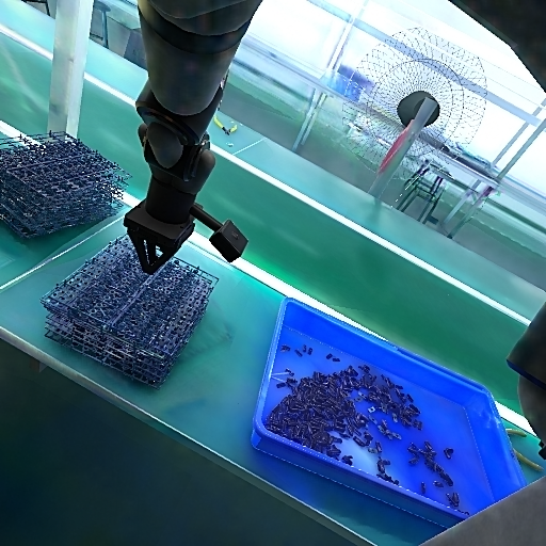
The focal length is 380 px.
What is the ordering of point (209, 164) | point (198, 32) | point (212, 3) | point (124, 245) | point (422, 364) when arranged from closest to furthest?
point (212, 3) < point (198, 32) < point (209, 164) < point (124, 245) < point (422, 364)

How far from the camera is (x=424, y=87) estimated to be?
1713 millimetres

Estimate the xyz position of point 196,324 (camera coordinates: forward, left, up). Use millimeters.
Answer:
(642, 130, -88)

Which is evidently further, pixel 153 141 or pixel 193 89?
pixel 153 141

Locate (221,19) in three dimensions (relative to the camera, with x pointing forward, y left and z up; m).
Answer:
(0.175, 0.024, 0.117)

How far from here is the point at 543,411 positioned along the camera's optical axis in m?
0.20

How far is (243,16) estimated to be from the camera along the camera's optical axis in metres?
0.18

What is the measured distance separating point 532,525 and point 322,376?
1.329 ft

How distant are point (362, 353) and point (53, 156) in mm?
684

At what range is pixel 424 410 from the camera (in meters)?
0.72

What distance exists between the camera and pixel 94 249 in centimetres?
68.8

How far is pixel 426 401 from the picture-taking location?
741 millimetres

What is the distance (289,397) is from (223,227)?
0.30m

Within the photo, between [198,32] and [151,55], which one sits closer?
[198,32]

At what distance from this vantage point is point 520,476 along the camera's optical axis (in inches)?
23.93

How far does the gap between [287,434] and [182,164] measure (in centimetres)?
40.0

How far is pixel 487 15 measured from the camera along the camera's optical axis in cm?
11.7

